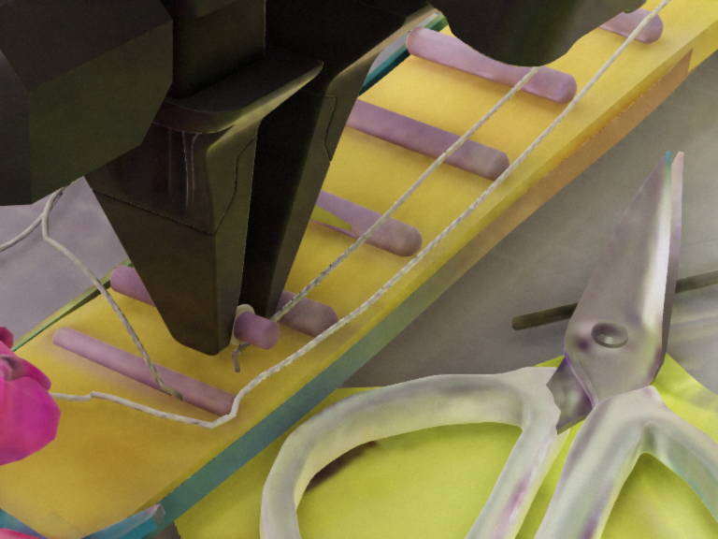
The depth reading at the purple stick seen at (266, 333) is 486 mm.
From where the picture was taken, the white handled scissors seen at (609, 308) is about 525 mm away.
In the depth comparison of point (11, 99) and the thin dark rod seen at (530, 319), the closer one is point (11, 99).
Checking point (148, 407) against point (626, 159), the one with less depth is point (148, 407).
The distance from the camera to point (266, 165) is 485 mm.
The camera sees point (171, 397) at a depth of 486 mm.
